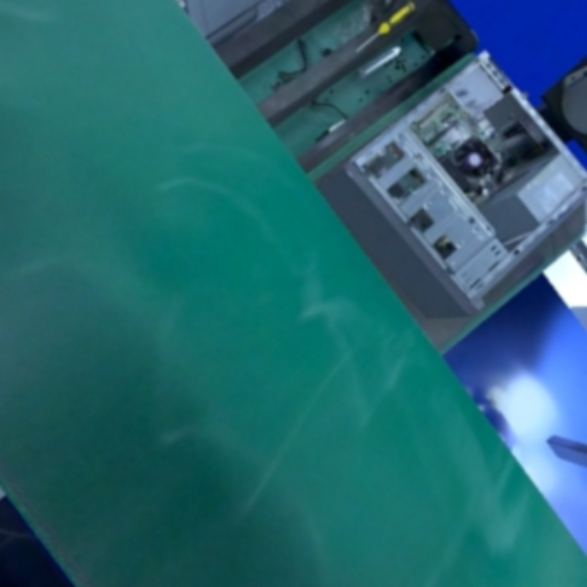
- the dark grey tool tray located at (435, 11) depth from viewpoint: 48 in
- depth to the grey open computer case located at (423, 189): 40 in
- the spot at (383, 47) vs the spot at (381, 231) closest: the spot at (381, 231)
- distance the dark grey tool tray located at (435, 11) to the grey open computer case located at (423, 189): 20 in
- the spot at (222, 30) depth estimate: 44 in
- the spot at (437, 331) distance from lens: 46 in
